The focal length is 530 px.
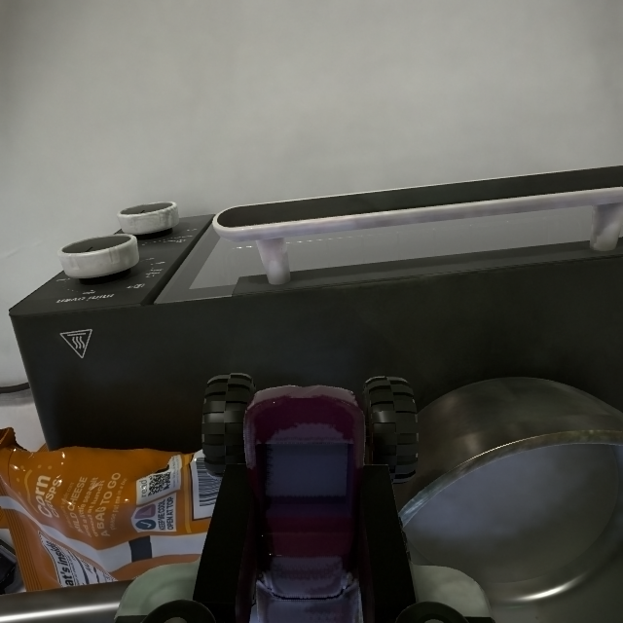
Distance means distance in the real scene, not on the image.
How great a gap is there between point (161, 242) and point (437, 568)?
1.003 ft

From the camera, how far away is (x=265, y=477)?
11.1 centimetres

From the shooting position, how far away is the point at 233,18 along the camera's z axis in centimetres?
40.3

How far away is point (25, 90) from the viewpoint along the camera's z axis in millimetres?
425

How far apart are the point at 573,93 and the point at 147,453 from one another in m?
0.395

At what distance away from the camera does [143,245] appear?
1.166 ft

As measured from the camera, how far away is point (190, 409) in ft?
0.879

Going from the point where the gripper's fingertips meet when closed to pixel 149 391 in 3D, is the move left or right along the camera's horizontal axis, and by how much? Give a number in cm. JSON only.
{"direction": "left", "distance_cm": 8.0}

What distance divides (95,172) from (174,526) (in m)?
0.312

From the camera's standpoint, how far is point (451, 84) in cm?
40.9

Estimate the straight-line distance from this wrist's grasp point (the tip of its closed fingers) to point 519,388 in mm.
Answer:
137

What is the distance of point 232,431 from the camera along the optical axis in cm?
12.6

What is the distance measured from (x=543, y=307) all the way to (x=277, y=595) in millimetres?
185

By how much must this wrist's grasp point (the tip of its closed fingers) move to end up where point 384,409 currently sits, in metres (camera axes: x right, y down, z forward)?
(0.019, -0.019, 0.007)

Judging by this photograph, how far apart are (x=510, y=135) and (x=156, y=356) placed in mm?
323

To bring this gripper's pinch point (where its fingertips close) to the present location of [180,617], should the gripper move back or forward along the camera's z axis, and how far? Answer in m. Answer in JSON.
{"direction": "back", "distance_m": 0.045}

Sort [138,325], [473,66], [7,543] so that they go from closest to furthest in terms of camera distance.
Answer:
[138,325] → [473,66] → [7,543]

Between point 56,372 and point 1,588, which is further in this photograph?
point 1,588

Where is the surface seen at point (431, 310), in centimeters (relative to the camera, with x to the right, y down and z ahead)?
(5.6, -0.1, 24.8)

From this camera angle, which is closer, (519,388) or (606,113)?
(519,388)

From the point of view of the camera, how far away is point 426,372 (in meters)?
0.256

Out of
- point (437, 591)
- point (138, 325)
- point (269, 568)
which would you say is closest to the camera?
point (437, 591)

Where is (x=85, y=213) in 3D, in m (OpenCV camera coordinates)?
(-0.192, -0.083, 0.450)

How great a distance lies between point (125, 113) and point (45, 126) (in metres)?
0.068

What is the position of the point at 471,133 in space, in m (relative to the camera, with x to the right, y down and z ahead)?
(0.126, -0.140, 0.418)

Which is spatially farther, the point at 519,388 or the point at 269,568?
the point at 519,388

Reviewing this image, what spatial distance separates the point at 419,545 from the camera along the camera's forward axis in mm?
278
